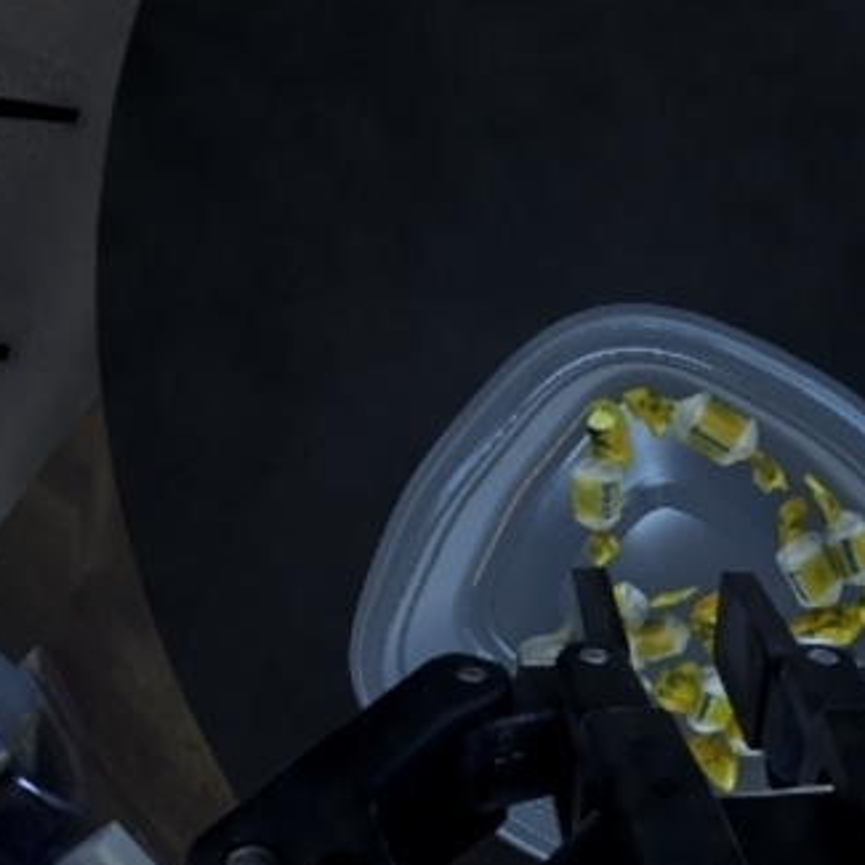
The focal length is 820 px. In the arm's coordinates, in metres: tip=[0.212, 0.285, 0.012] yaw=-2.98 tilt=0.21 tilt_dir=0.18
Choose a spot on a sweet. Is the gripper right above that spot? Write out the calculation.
Sweet: pixel (602, 483)
Where the gripper would land: (673, 482)
Gap right in the image ≈ -0.022 m
Gap up in the image ≈ 0.002 m
Image right, in the arm's axes = (cos(yaw), sin(yaw)) = (cos(-2.98), sin(-2.98)) = (-0.987, -0.161)
Image up, in the arm's axes = (-sin(yaw), cos(yaw)) = (0.161, -0.987)
Move = gap right · image right + gap up · image up = -0.022 · (-0.987, -0.161) + 0.002 · (0.161, -0.987) = (0.022, 0.002) m
Goal = tip + move = (0.212, 0.285) + (0.022, 0.002) = (0.234, 0.287) m
Length of the move = √(0.022² + 0.002²) = 0.022 m
Lined up (within 0.02 m)? 0.022 ≥ 0.02, so no
